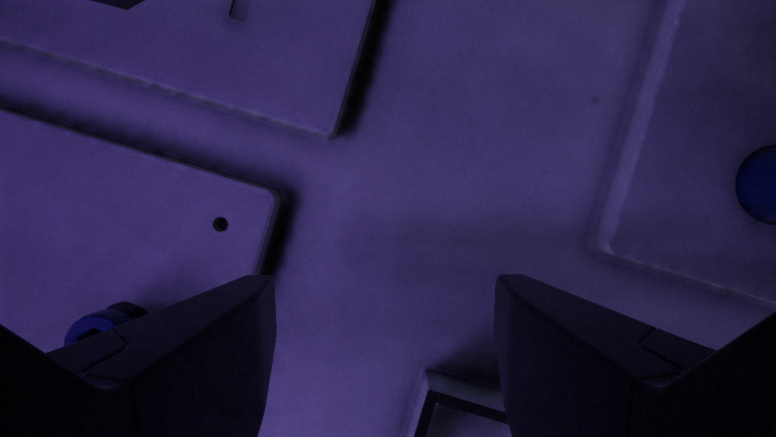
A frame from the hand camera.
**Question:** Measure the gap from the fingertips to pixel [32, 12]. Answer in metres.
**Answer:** That's about 0.112 m.

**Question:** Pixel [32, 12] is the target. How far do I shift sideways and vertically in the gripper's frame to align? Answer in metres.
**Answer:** The gripper should go 0.079 m left and 0.041 m up.

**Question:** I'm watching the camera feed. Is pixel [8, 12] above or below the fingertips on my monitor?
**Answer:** In the picture, pixel [8, 12] is above the fingertips.

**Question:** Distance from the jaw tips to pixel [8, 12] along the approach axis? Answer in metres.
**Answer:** That'd be 0.069 m.

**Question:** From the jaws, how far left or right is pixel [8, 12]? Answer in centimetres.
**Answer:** Probably 8.4 cm left.

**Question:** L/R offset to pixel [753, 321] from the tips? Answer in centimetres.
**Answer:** 8.6 cm right, more or less.

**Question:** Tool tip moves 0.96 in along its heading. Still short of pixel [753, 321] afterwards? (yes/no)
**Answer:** yes

